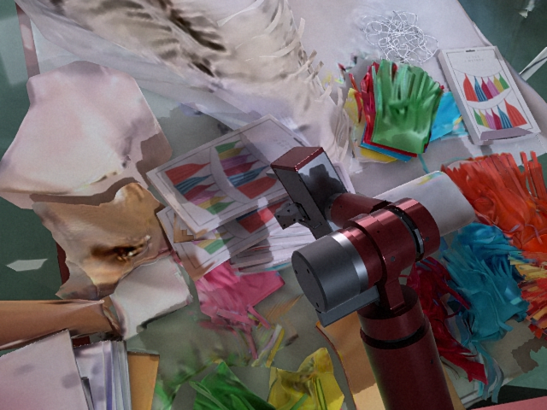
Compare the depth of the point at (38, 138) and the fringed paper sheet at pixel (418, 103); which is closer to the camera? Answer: point at (38, 138)
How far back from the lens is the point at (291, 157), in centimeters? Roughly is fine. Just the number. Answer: 49
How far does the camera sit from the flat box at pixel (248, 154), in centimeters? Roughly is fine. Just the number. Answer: 68
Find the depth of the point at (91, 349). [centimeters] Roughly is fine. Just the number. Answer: 62
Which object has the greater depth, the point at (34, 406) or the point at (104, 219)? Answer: point at (104, 219)
